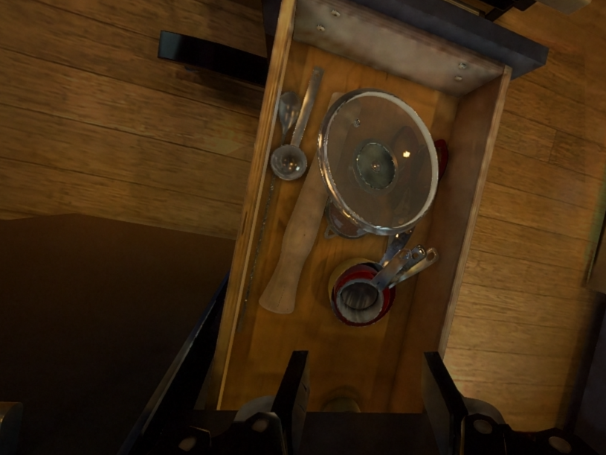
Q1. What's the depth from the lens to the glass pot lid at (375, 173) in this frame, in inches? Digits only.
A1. 14

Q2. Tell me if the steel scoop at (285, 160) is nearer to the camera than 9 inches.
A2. no

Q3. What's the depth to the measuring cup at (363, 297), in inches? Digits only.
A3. 15

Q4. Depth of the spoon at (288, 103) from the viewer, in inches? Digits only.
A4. 15

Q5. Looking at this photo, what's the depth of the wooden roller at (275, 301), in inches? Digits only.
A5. 15

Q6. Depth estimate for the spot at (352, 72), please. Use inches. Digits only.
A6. 15

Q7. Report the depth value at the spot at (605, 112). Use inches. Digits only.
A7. 40

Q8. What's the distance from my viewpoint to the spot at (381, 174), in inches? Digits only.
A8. 14

